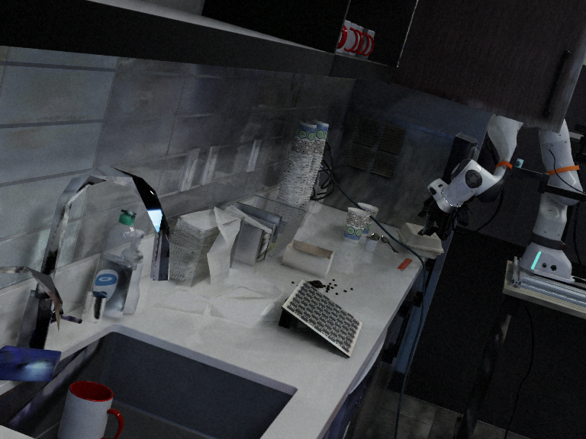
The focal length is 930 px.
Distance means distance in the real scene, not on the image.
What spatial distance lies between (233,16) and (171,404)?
88.8 centimetres

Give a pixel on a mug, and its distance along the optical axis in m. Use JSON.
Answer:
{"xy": [91, 406], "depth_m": 1.739}

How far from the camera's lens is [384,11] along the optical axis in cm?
316.5

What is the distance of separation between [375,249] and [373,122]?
0.75 m

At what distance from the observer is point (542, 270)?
358.2cm

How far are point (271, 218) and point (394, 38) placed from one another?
0.80 meters

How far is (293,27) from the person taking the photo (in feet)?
6.96

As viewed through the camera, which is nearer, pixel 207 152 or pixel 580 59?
pixel 207 152

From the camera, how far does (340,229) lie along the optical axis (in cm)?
362.6

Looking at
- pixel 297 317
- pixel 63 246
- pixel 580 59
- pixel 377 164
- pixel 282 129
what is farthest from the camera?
pixel 377 164

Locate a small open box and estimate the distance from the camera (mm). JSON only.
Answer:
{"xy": [306, 252], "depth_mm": 2812}

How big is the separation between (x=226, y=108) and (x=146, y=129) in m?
0.56

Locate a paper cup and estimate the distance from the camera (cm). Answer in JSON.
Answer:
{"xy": [353, 226], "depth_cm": 343.3}

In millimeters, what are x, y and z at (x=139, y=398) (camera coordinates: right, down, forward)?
(-328, 382, 1988)

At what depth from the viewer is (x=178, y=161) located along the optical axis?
2.36 meters

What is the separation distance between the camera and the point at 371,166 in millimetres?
3996

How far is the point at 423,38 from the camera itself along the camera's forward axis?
314.0 cm

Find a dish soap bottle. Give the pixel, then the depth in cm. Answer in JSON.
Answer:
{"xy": [114, 255], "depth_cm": 196.4}

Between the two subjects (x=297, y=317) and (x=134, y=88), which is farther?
(x=297, y=317)

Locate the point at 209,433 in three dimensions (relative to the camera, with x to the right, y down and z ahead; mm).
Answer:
(-176, 451, 1959)

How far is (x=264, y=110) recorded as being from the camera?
3.01 m
